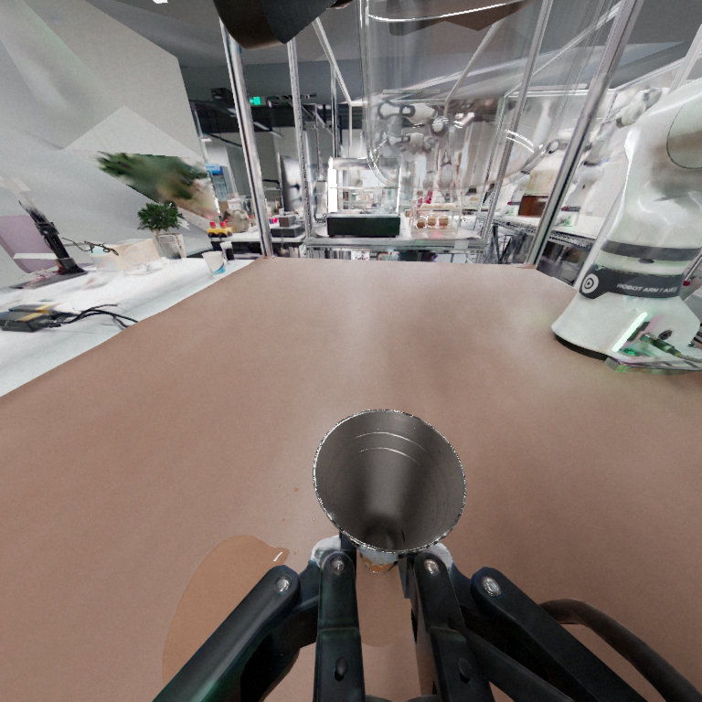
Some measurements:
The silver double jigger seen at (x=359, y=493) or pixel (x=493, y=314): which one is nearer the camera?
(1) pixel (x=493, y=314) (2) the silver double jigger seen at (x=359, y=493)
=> (2) the silver double jigger seen at (x=359, y=493)
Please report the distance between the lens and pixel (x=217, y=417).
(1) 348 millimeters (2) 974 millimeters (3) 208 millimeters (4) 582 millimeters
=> (1) 348 millimeters
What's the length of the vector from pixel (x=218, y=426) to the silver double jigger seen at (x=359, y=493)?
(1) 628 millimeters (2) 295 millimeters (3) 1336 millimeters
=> (2) 295 millimeters
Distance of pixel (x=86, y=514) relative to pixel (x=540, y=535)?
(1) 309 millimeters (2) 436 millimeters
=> (2) 436 millimeters
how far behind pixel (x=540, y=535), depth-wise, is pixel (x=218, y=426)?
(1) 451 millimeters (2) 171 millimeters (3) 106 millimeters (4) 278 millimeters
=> (3) 106 millimeters
